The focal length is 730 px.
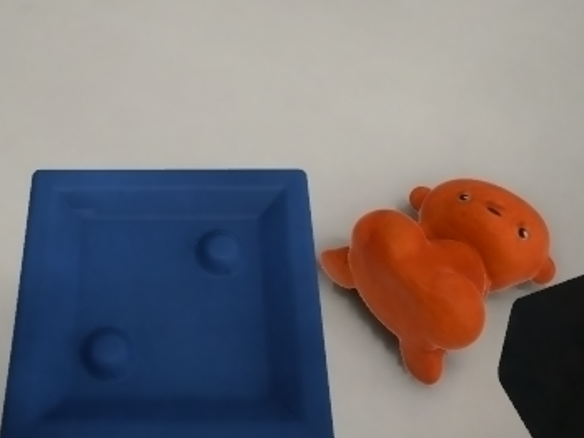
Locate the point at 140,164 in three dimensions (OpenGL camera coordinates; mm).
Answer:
(-69, 25, -327)

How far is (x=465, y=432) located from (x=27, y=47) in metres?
0.27

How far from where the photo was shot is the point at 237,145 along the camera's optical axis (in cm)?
33.9

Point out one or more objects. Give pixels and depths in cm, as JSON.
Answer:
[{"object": "blue cube", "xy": [138, 403], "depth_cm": 11.8}]

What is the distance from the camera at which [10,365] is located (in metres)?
0.12

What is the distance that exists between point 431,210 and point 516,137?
84mm

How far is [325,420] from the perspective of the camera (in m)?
0.12

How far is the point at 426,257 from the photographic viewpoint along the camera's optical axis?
0.27m

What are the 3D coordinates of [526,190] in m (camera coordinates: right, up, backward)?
(0.104, 0.013, -0.346)

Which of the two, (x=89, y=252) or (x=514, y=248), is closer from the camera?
(x=89, y=252)

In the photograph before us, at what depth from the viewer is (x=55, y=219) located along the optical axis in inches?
5.15

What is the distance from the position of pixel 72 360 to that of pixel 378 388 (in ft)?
0.62

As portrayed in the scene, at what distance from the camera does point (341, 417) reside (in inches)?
11.15

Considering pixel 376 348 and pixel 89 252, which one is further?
pixel 376 348

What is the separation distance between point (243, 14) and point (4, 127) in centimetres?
13.8

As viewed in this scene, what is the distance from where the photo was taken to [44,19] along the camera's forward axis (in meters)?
0.36

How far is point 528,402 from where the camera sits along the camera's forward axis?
8.8 centimetres

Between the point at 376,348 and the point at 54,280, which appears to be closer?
the point at 54,280
